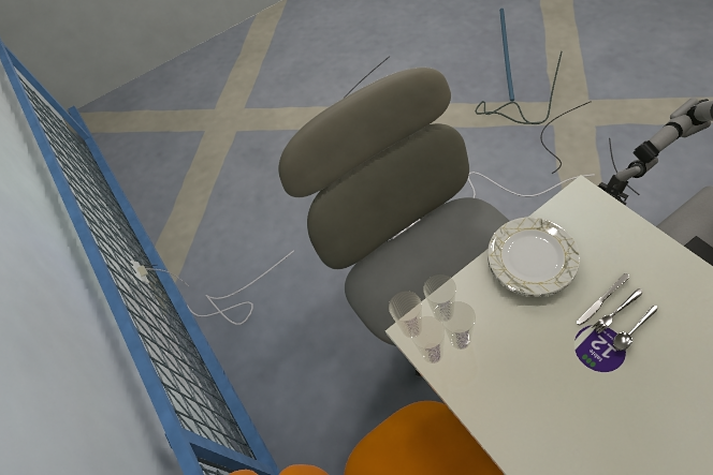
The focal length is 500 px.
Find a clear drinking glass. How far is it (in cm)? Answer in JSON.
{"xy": [464, 316], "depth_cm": 128.9}
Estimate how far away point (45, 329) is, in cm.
122.6
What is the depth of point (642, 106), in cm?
270.6
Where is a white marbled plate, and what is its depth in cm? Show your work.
Position in the image: (518, 261)
Opposite edges: (487, 255), (579, 255)
Size in the image = 579 - 487 = 92 px
Real size ≈ 25.4 cm
Distance from the camera = focal length * real size / size in the image = 500 * 25.4 / 92 = 138.0 cm
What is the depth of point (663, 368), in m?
1.228
